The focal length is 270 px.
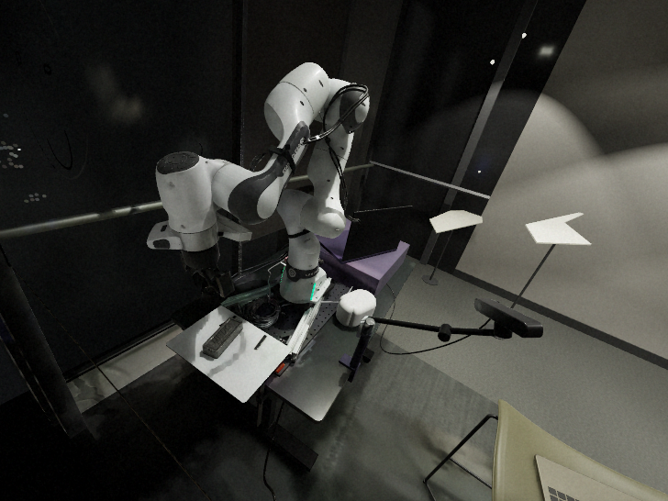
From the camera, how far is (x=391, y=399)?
1626 mm

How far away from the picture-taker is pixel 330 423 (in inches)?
56.68

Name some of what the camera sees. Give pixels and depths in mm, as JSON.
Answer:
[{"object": "dark grey block", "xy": [228, 332], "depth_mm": 810}, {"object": "seat", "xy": [508, 482], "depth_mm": 687}, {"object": "white board", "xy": [239, 372], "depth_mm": 739}, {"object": "white rounded cube", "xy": [363, 306], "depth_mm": 1004}]

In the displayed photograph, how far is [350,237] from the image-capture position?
3.645 feet

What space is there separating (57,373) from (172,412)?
525mm

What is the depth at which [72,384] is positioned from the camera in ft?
4.485

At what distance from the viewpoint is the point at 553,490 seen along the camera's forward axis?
68.8 cm

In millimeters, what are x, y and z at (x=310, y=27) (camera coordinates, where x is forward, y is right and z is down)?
(1732, -144, -1392)

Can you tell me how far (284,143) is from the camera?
570 mm

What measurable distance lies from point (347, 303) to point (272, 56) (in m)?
1.489

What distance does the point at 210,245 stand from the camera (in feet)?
1.882

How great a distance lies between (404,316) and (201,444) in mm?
1660

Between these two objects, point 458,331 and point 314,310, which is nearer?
point 458,331

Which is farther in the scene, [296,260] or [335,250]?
[335,250]

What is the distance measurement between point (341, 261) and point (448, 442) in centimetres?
119.4

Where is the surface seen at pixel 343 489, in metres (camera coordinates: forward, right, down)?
(1.201, 0.044, 1.069)

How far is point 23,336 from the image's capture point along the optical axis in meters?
0.897

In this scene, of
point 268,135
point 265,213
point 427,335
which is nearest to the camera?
point 265,213
